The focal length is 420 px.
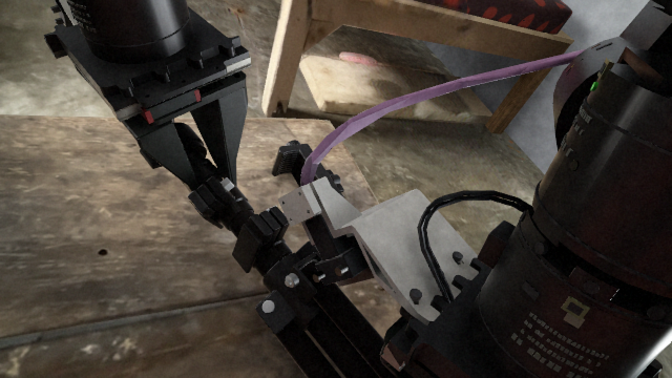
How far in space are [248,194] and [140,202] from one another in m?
0.086

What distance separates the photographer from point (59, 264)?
273 millimetres

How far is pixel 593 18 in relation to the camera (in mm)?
1550

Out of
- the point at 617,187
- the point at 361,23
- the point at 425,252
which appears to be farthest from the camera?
the point at 361,23

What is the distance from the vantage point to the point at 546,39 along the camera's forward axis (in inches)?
59.83

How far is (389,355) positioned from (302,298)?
0.294 ft

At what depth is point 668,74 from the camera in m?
0.110

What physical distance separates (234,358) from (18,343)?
120mm

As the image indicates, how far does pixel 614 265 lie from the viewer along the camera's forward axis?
0.381 feet

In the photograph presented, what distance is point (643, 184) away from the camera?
107 mm

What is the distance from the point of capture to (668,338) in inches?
4.95

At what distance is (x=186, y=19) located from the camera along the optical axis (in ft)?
0.764

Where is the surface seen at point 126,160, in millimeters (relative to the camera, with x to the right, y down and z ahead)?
(-173, -24, 350)

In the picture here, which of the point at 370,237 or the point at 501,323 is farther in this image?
the point at 370,237

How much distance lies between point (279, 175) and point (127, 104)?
0.191m

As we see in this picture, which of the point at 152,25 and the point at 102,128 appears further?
the point at 102,128

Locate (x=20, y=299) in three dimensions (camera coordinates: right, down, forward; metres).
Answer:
(-0.187, 0.066, 0.251)

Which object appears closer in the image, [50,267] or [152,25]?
[152,25]

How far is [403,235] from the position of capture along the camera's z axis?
197mm

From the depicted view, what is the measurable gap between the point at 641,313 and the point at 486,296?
0.050 m

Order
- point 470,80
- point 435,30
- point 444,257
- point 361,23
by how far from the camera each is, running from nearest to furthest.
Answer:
point 444,257 → point 470,80 → point 361,23 → point 435,30

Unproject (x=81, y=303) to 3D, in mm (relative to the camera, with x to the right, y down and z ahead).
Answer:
(-157, 71, 261)

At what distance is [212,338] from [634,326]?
0.234 metres
